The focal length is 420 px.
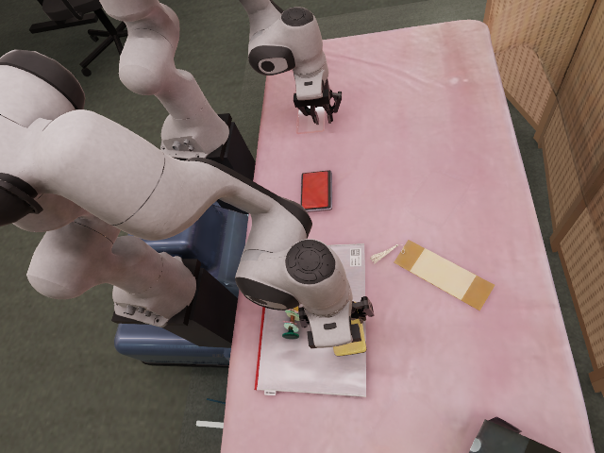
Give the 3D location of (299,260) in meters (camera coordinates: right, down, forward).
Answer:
(-0.003, 0.049, 0.597)

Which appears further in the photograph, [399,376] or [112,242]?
[399,376]

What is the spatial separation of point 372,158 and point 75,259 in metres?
0.764

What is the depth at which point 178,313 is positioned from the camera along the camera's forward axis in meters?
1.031

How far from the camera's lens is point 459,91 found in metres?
1.188

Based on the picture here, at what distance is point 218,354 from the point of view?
137.7 cm

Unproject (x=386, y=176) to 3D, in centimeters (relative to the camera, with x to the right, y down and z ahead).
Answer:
(22.4, -13.2, 110.9)

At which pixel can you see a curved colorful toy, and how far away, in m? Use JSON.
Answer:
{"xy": [293, 317], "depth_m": 0.955}

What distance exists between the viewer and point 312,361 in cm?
91.9

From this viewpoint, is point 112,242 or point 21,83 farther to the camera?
point 112,242

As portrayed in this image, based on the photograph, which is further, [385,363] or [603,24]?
[603,24]

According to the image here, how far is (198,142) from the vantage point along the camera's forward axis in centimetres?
121.2

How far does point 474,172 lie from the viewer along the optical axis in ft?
3.471

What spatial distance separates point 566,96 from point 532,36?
11.60 inches

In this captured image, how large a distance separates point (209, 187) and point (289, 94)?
2.831 ft

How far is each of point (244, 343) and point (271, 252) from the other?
1.351 feet

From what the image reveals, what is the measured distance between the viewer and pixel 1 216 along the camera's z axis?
0.449 m

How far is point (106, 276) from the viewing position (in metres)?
0.791
